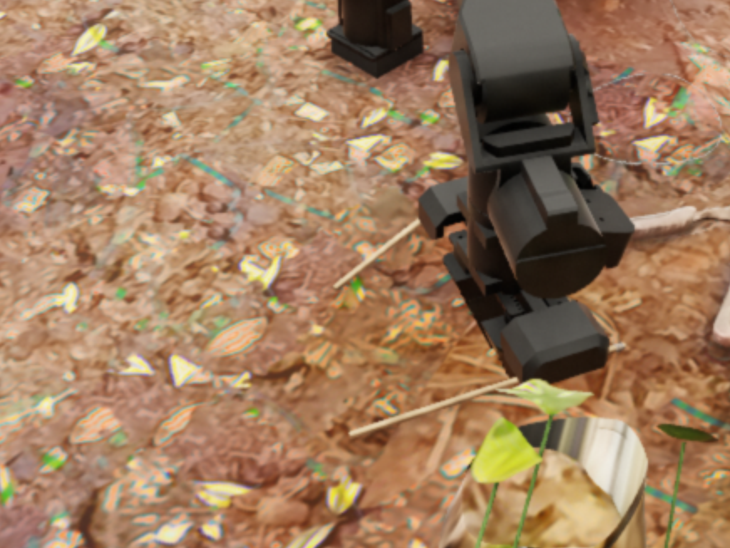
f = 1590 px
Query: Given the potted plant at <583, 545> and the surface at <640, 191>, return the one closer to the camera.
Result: potted plant at <583, 545>
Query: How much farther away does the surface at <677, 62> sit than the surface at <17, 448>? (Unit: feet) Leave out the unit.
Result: 0.9
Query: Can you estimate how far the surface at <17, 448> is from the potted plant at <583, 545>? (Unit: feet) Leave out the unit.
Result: 1.5
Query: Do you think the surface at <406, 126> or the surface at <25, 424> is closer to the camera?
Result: surface at <25, 424>
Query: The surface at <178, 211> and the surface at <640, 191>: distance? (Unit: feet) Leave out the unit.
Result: 1.2
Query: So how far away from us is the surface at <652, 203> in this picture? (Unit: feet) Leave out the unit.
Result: 4.2
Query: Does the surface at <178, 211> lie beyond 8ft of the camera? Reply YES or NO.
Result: NO.
